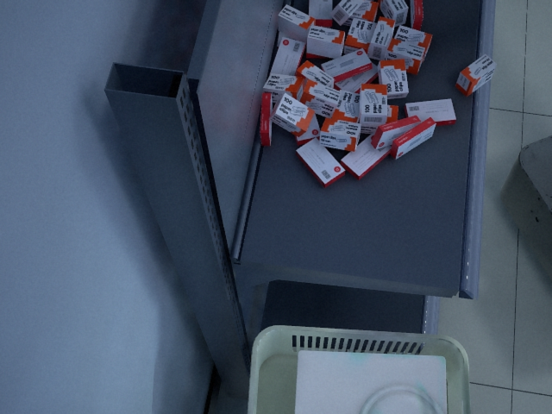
What's the camera-distance offset of the spot at (475, 328) beyond the spot at (316, 248)? approx. 0.884m
Which is the more faraway one, the paper clip box at (302, 115) or the spot at (130, 48)? the paper clip box at (302, 115)
From where this photo was taken, how far away is the spot at (283, 364)? approx. 1.378m
Can you tell me which is farther away, the spot at (540, 403) or the spot at (295, 24)? the spot at (540, 403)
How far off is the spot at (130, 48) from the paper clip box at (302, 115)? approx. 0.324m
In this photo, does the spot at (162, 392) lie less than 0.5m from the point the shot was taken from? (yes/no) no
How long would a straight line from the spot at (540, 403) to the spot at (475, 328) be? approx. 0.229m
